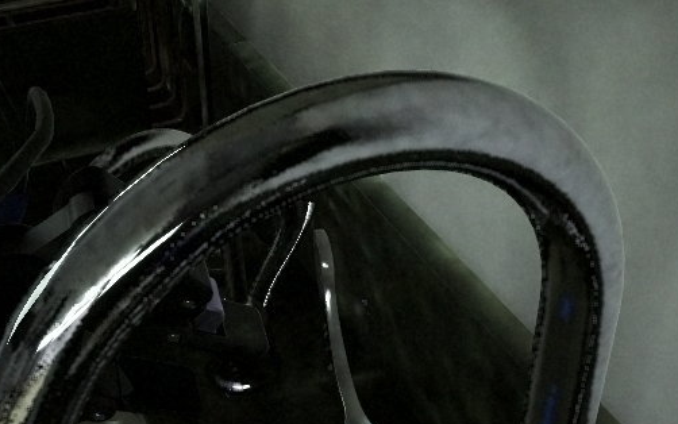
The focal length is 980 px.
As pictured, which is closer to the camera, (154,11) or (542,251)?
(542,251)

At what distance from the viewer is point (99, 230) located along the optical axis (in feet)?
0.50

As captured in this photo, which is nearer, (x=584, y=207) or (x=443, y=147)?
(x=443, y=147)

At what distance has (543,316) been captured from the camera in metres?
0.23

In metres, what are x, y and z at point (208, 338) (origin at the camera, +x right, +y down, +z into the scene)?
(-0.047, 0.045, 0.350)

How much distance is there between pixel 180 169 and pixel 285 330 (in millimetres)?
408

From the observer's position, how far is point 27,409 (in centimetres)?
15.5

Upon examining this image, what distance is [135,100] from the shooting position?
0.57m

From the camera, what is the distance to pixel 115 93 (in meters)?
0.57

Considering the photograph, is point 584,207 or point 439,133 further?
point 584,207

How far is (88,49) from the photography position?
0.54 metres

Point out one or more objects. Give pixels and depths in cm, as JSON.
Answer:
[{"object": "faucet spout", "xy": [558, 411], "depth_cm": 24.0}]

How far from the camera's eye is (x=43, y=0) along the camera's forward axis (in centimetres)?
52.0

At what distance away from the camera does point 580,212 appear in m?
0.20

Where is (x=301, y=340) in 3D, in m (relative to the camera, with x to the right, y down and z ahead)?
(-0.021, 0.072, 0.547)

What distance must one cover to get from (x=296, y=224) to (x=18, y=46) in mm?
183

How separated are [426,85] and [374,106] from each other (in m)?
0.01

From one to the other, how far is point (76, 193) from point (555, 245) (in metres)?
0.15
